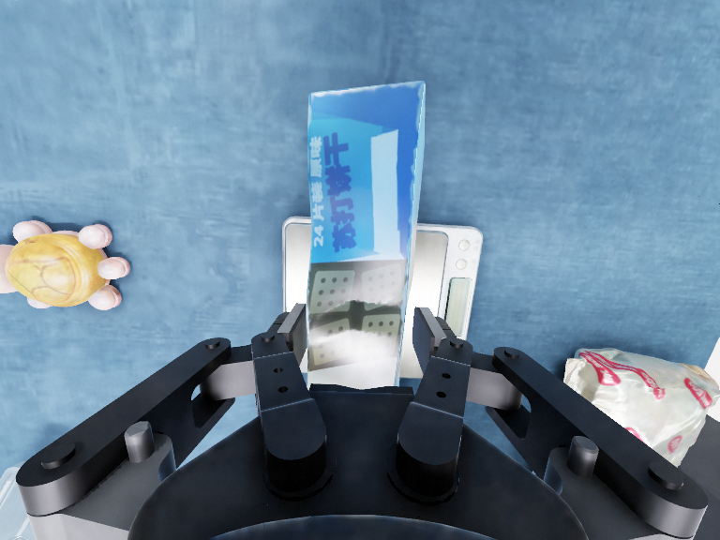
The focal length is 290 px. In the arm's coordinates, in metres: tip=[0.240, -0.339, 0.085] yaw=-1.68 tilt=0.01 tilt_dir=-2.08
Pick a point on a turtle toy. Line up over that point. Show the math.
Turtle toy: pixel (39, 274)
Where the gripper would land: (361, 304)
Gap right in the picture ≈ -0.184 m
Gap up in the picture ≈ 0.018 m
Picture right, in the arm's axes = (cos(yaw), sin(yaw)) = (cos(-1.68), sin(-1.68)) = (-0.109, -0.994)
Picture up, in the arm's axes = (-sin(yaw), cos(yaw)) = (0.994, -0.109)
Move = gap right × picture right + gap up × picture up = -0.184 × (-0.109, -0.994) + 0.018 × (0.994, -0.109) = (0.038, 0.181) m
New position = tip + move = (0.240, -0.339) + (0.038, 0.181) = (0.278, -0.158) m
Length of the move = √(0.038² + 0.181²) = 0.185 m
Lined up before moving (within 0.02 m)? 0.185 ≥ 0.02, so no
